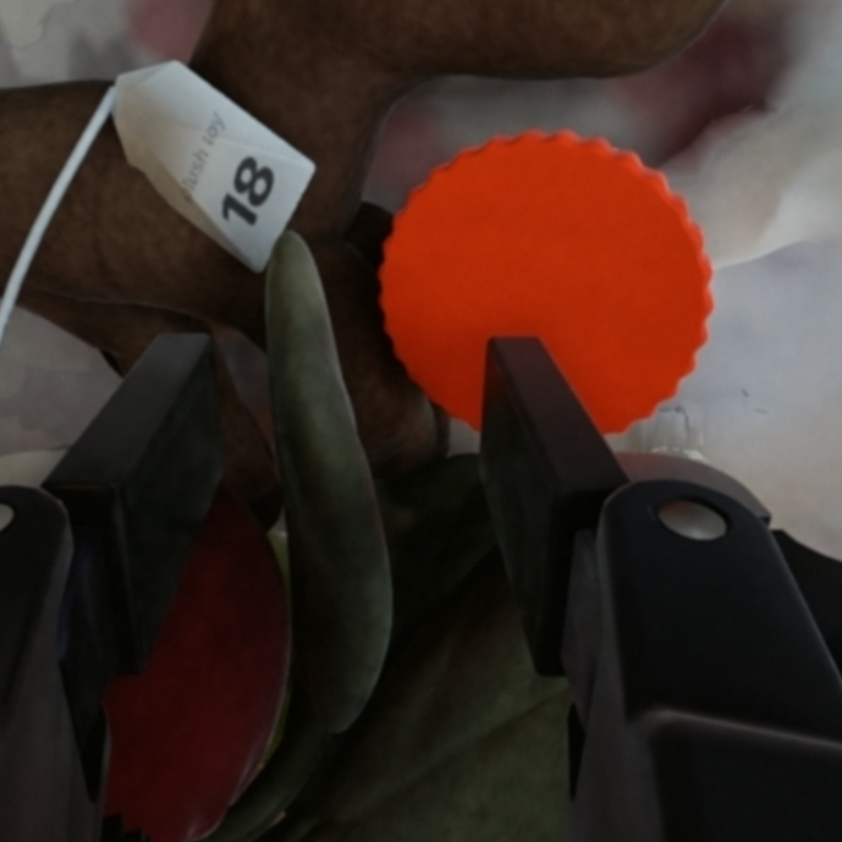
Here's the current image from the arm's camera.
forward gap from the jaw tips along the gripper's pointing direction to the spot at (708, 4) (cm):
2.5
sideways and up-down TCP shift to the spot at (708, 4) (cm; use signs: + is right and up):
+5.3, +5.3
